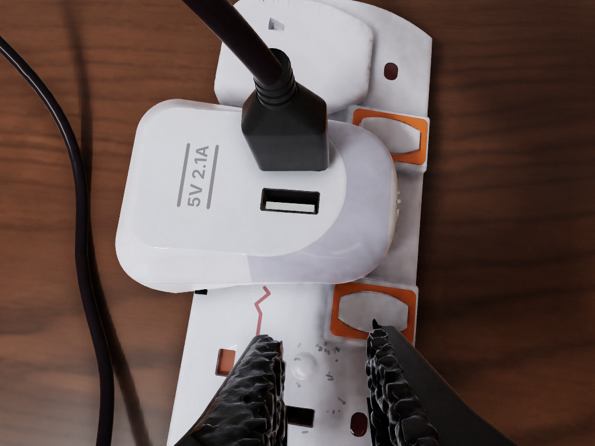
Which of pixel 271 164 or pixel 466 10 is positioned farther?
pixel 466 10

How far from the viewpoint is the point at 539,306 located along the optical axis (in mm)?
146

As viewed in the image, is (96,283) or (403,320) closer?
(403,320)

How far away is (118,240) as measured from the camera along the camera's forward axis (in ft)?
0.347

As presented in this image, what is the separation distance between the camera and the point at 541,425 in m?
0.138

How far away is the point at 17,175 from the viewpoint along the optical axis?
17.0cm

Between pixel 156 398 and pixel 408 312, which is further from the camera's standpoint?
pixel 156 398

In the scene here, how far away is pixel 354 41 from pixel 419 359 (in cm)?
10.5

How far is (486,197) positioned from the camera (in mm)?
156

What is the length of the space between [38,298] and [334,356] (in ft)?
0.359

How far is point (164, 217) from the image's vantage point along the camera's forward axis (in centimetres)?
10.0

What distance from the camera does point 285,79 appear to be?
6.8cm

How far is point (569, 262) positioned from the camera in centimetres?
14.9

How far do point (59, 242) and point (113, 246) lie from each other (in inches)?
0.81

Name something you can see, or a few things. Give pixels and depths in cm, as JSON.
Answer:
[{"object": "black usb plug", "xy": [291, 132], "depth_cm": 8.1}, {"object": "black charger cable", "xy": [106, 432], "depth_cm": 13.5}, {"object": "white charger", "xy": [167, 225], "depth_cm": 10.0}]

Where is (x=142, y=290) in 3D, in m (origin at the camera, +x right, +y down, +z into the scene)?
(-0.055, 0.024, 0.156)

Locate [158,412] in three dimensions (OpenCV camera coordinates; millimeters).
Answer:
(-46, 63, 146)

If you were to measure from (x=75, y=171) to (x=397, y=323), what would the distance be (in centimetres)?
12.6
